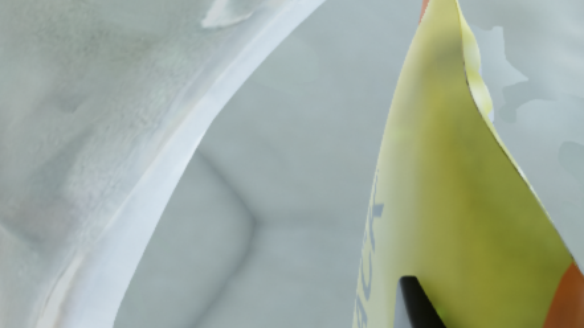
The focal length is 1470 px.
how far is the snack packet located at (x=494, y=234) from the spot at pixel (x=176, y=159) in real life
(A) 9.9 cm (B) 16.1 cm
B

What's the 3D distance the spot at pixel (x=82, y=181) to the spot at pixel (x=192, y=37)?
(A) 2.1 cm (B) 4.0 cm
B

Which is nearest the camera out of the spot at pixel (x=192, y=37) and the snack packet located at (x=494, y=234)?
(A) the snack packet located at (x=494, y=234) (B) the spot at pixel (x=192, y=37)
A

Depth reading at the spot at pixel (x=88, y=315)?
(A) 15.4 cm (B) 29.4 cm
B

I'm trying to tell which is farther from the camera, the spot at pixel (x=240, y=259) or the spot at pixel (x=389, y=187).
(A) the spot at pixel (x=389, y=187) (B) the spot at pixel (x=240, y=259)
B

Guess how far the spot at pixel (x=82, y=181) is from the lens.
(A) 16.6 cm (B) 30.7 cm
B

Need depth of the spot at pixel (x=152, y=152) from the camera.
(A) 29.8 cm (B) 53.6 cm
A

